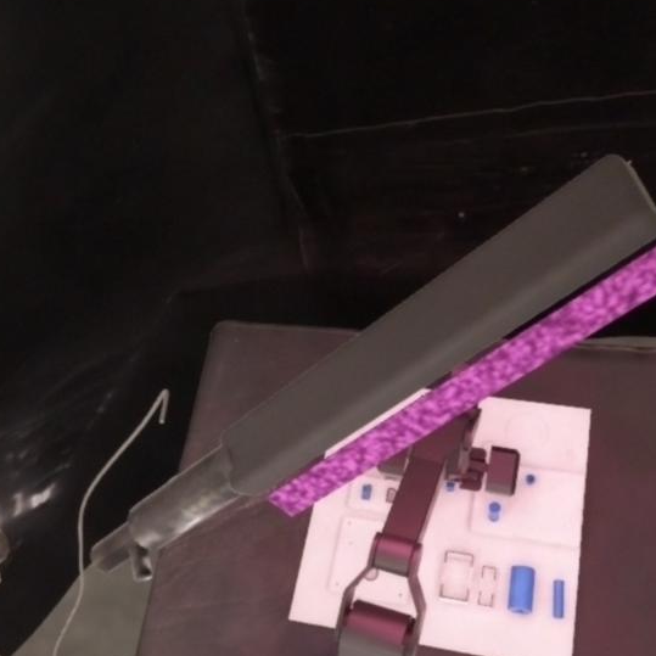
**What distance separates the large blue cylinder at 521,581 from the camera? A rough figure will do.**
1.2 m

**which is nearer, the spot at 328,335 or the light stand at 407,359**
the light stand at 407,359

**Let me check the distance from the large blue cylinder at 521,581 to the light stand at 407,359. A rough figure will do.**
0.7 m

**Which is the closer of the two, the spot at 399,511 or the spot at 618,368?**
the spot at 399,511

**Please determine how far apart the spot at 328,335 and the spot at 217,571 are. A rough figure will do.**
0.4 m

